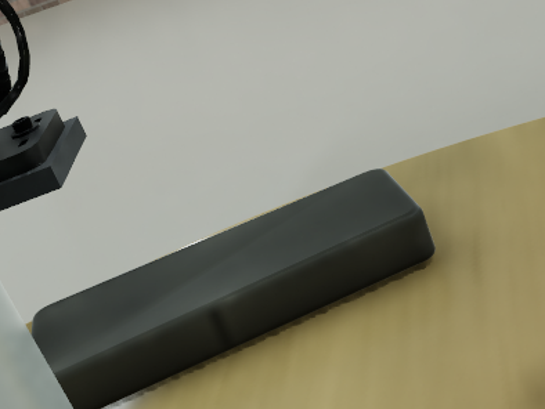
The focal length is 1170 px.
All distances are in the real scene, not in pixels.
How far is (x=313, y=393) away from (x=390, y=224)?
0.189 feet

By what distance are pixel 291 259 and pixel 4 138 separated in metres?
0.311

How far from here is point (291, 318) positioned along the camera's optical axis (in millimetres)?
319

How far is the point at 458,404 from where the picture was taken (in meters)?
0.256

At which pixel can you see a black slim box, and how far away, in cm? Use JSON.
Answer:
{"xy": [82, 350], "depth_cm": 32.0}

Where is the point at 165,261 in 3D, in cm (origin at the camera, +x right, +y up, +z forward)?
(-3.2, -1.7, 35.2)

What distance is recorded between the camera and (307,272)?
1.039ft

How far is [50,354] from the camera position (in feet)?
1.065

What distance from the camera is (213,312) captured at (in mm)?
315

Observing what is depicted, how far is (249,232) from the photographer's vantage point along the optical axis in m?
0.350

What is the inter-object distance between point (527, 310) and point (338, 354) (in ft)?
0.160

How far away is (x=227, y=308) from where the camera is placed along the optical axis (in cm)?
31.5

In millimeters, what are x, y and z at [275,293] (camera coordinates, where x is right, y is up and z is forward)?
(1, -24, 317)

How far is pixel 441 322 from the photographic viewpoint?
0.955 ft
